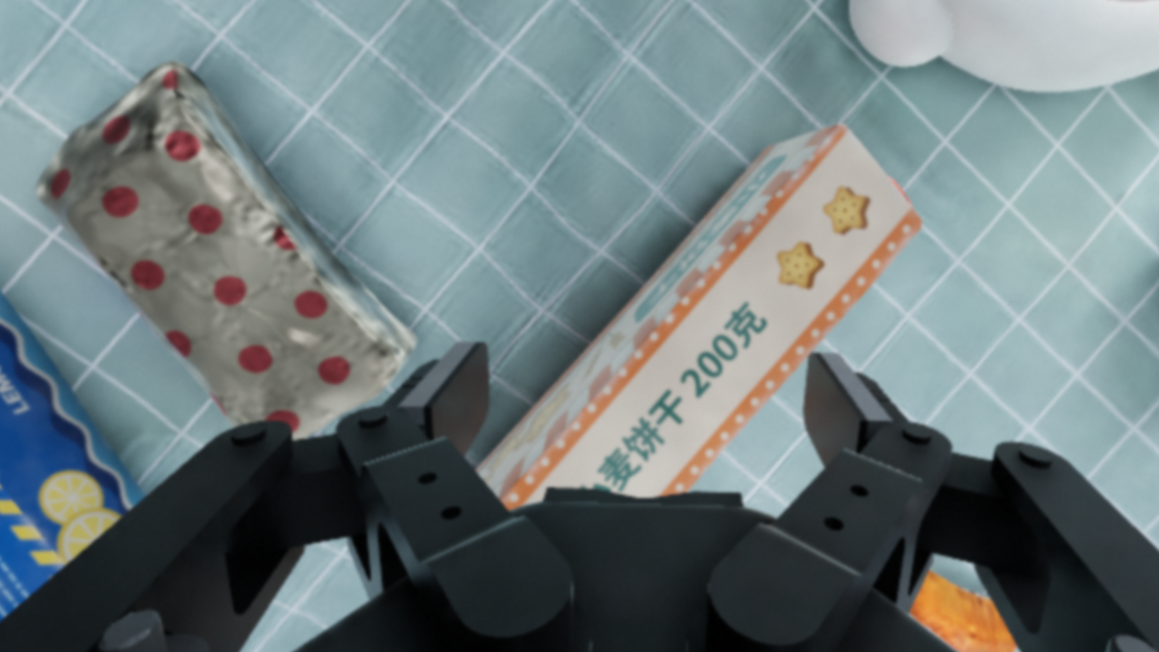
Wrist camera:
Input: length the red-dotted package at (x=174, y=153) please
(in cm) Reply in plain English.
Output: Around 14.8 centimeters long.
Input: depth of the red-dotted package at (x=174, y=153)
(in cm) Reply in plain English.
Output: 20.6 centimeters, roughly.
